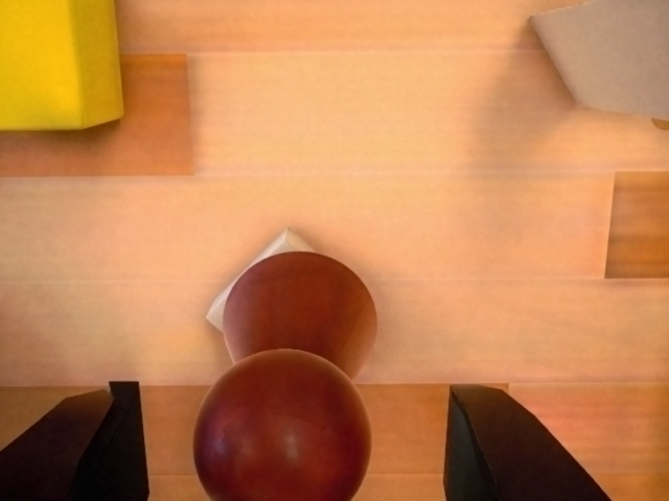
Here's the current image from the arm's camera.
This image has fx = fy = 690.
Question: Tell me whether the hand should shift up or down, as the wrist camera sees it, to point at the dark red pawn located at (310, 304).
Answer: up

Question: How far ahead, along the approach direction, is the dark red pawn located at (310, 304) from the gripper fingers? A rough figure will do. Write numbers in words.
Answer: three centimetres

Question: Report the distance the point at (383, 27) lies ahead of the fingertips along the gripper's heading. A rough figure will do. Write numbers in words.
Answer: seven centimetres

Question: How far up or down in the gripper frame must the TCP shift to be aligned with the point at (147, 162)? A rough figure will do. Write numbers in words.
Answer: up: four centimetres

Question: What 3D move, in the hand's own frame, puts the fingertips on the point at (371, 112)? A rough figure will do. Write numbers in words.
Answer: right: two centimetres, up: five centimetres, forward: seven centimetres

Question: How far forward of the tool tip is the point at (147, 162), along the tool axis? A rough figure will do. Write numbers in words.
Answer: seven centimetres

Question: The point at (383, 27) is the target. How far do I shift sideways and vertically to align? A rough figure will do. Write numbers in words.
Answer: right: two centimetres, up: seven centimetres

